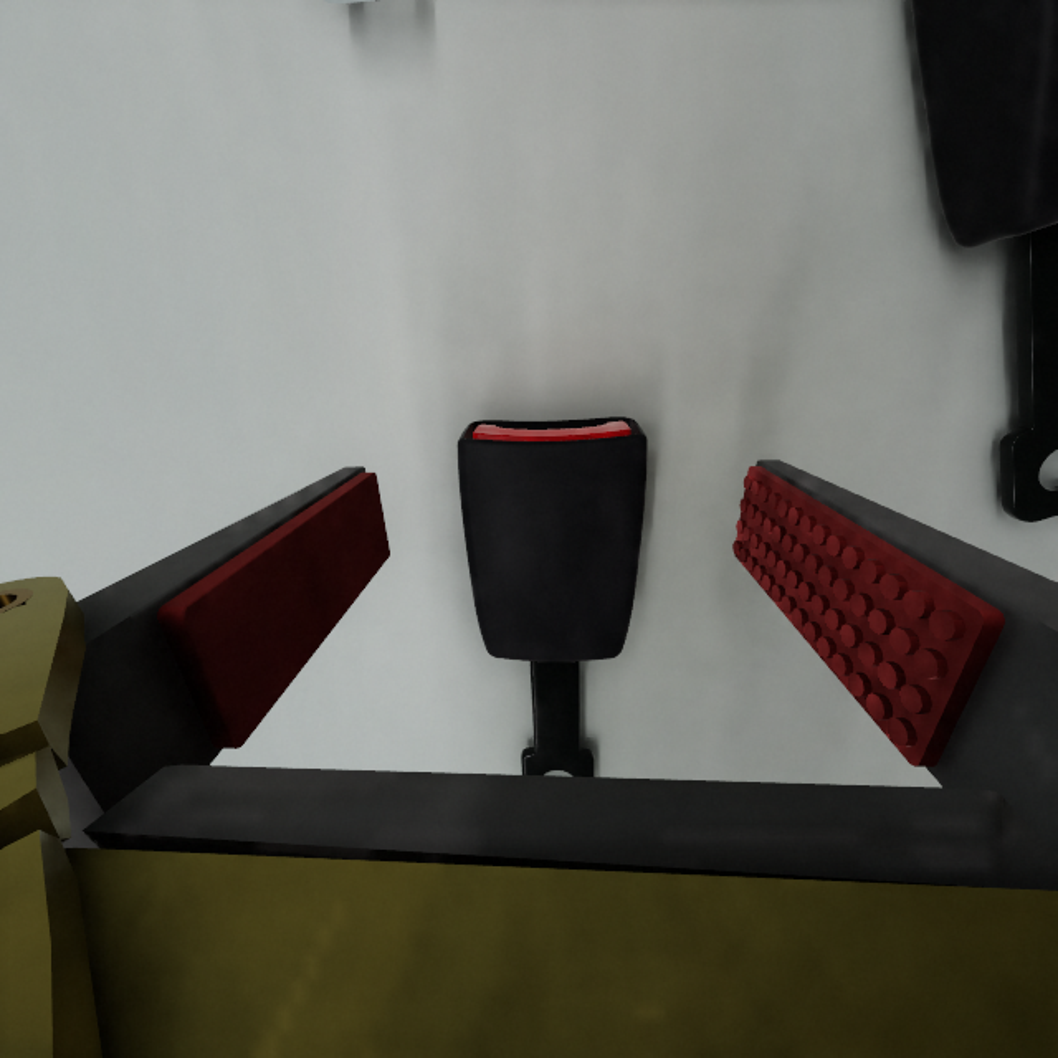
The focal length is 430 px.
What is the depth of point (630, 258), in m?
0.122
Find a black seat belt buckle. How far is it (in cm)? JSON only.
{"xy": [531, 595], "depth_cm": 12.3}
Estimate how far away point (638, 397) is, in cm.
13.3
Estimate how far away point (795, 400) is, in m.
0.132
